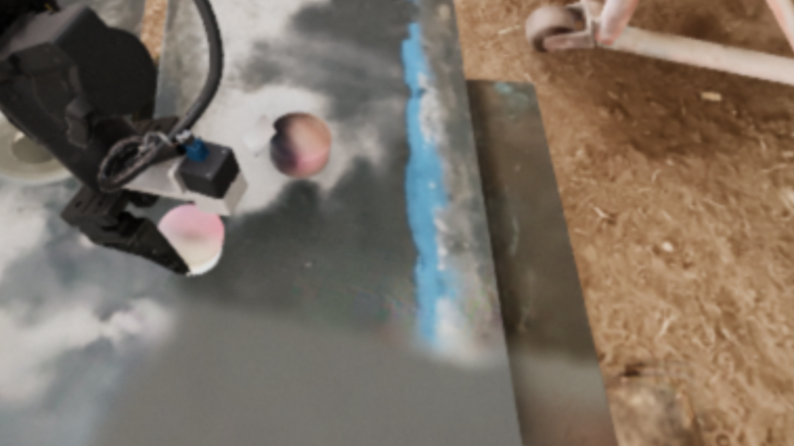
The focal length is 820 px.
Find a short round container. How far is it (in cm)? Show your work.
Location: (296, 143)
Edges: (247, 144), (331, 144)
Size in the image = 331 - 247 = 84 px
Actual size: about 7.8 cm
Depth = focal length * actual size / size in the image = 820 * 7.8 / 84 = 76.1 cm
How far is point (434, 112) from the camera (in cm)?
84.9
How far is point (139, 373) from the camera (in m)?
0.658
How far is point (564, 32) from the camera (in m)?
1.894
